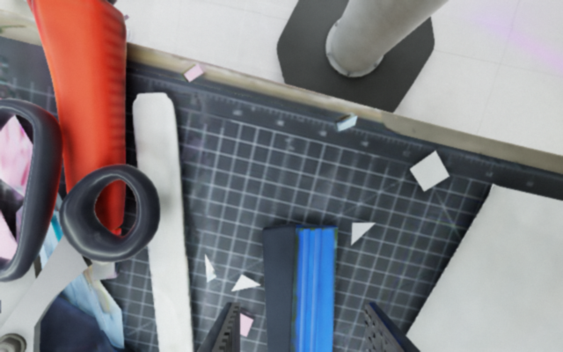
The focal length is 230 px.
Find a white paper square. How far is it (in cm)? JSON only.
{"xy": [425, 172], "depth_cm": 13.5}
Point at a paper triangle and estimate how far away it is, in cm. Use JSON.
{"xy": [361, 226], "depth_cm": 14.1}
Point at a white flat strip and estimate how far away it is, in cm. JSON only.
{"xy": [161, 118], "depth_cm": 13.1}
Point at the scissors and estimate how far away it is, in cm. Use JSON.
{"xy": [82, 238], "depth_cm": 11.5}
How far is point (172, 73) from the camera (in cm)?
13.4
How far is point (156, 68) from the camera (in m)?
0.133
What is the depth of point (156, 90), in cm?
13.3
